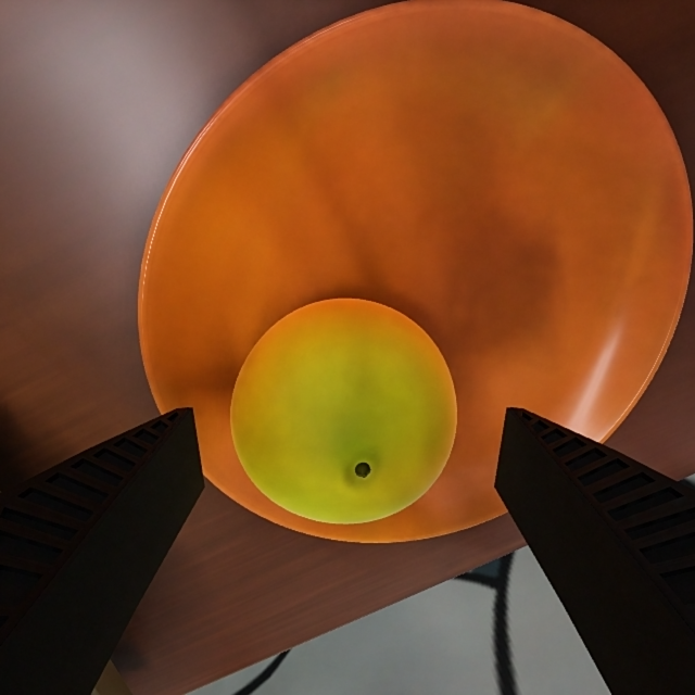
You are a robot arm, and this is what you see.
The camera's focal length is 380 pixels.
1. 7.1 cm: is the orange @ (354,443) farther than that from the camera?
yes
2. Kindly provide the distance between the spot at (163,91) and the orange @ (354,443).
11.6 cm
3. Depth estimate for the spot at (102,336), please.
14.1 cm
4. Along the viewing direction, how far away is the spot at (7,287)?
12.9 cm
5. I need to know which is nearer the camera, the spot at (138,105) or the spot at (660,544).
the spot at (660,544)
